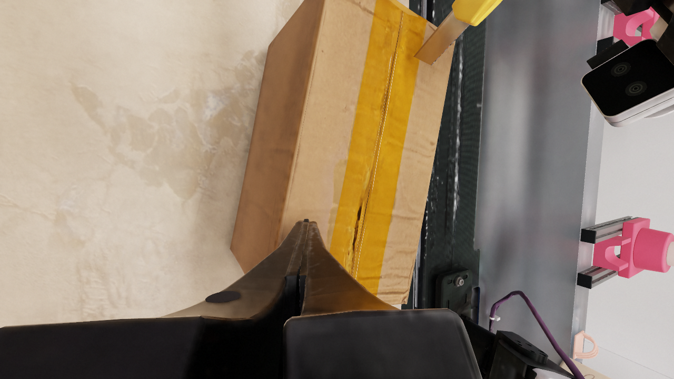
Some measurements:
the point at column 144, row 112 range from camera: 234 millimeters
lens-to-point at column 236, row 152 distance: 273 millimeters
the yellow utility knife at pixel column 427, row 53 distance from lens: 167 millimeters
camera depth of the pale pink d-shaped clip at pixel column 593, row 354: 674 millimeters
